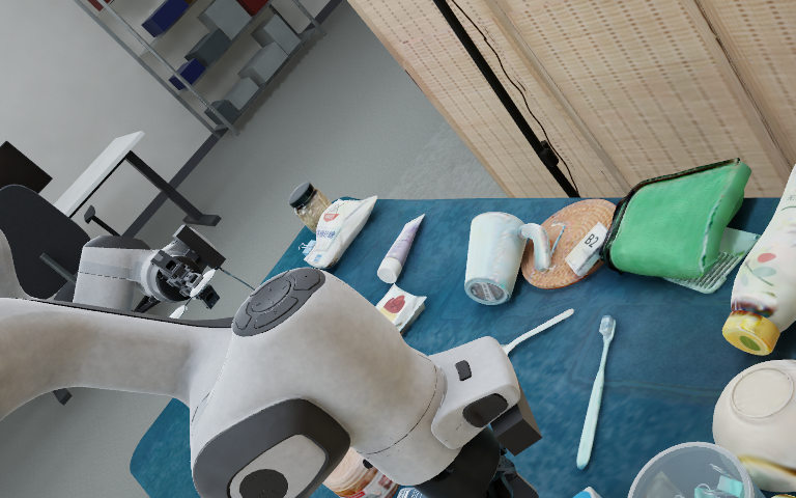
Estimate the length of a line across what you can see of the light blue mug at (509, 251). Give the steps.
Real size ≈ 11.9 cm
Edge pixels: (504, 301), (514, 215)
Apparent size = √((514 − 504)² + (301 − 215)²) = 87 px
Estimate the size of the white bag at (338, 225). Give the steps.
Real size ≈ 15.7 cm
Edge pixels: (310, 264), (357, 200)
Apparent size = √((357 − 310)² + (264 − 200)²) = 79 px
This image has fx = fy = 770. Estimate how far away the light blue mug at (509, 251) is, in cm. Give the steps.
Distance from the camera = focal length × real size ÷ apparent size = 770 × 11.9 ÷ 87 = 105.3 cm
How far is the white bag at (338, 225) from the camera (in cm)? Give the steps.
Distance from the camera = focal length × real size ÷ apparent size = 770 × 15.7 ÷ 79 = 153.0 cm
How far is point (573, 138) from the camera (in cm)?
199.4
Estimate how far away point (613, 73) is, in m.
1.696
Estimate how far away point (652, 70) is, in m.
1.611
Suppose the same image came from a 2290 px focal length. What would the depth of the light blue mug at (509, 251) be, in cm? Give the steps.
Distance from the camera = focal length × real size ÷ apparent size = 2290 × 11.9 ÷ 87 = 313.2 cm
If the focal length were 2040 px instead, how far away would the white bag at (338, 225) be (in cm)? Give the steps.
Distance from the camera = focal length × real size ÷ apparent size = 2040 × 15.7 ÷ 79 = 405.4 cm
